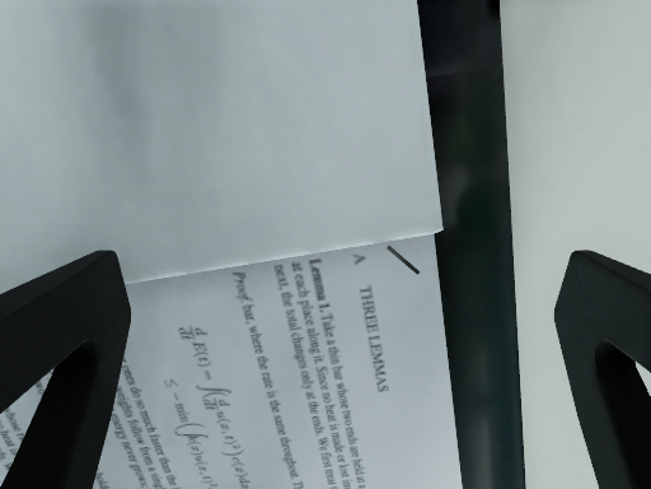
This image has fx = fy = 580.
Query: For the point at <150, 445> and the point at <296, 251>, how much farther from the camera is the first? Round it. Tell me briefly.
Result: My estimate is 4 centimetres.
Query: the point at <303, 373> or the point at <575, 355> nearer to camera
Tell me briefly.
Result: It's the point at <575, 355>.
Query: distance from camera to the point at <206, 232>? Round it. Tell me briefly.
Result: Maybe 11 centimetres.
Query: how far between the point at <303, 373> and the point at <296, 251>
Round it. Tell me briefly.
Result: approx 5 centimetres
Query: What's the camera depth reading for the point at <373, 461>? Round it. Tell me briefly.
Result: Roughly 16 centimetres from the viewpoint.
Query: What is the depth value of the point at <95, 172>? Round it. Tell me briefly.
Result: Maybe 11 centimetres.
Query: How far does the point at <373, 461> sit from the point at <150, 445>? Round it. Tell me briefly.
Result: About 6 centimetres apart.
Query: How far does the point at <575, 355> sit from the point at <95, 172>? Round it. Tell me briefly.
Result: They're about 9 centimetres apart.
